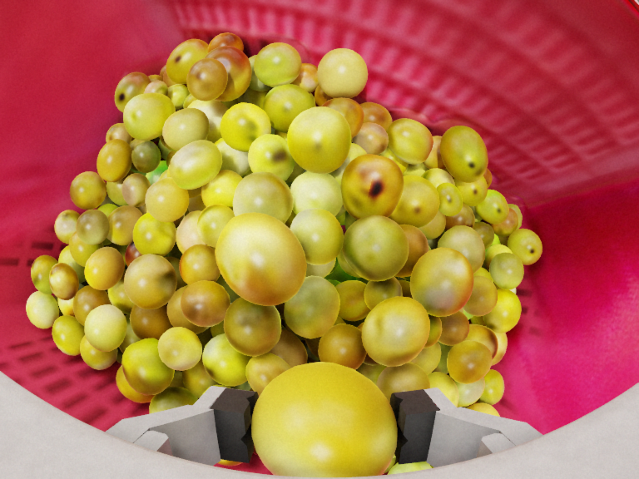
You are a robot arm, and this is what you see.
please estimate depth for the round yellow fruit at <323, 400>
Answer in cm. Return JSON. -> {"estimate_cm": 5.6}
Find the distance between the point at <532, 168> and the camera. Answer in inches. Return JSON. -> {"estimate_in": 8.4}
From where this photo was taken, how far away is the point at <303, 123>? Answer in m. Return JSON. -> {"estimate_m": 0.158}
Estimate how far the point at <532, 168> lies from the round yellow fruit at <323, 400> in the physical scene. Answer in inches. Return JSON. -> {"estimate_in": 11.0}
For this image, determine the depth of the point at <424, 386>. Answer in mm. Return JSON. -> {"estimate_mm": 152}
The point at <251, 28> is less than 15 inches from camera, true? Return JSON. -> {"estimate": true}
